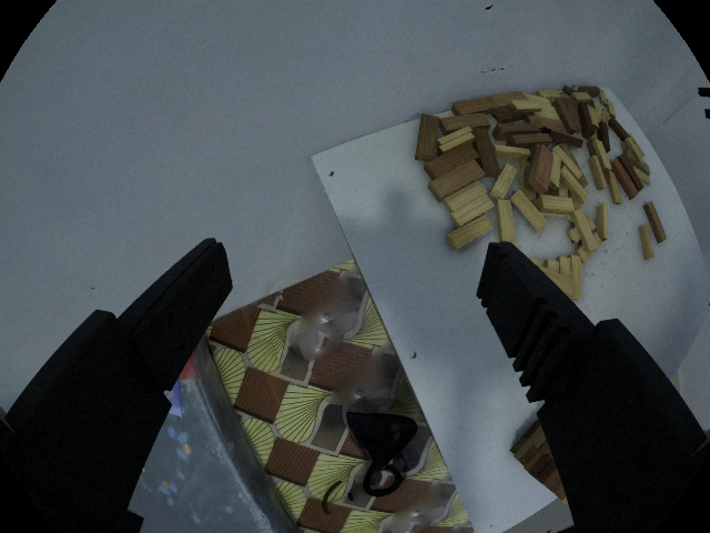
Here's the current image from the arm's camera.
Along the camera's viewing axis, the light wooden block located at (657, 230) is 0.24 m out.
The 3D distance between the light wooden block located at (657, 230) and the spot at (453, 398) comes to 0.43 m.
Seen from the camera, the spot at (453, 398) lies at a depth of 0.24 m.
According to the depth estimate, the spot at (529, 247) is 0.26 m from the camera.
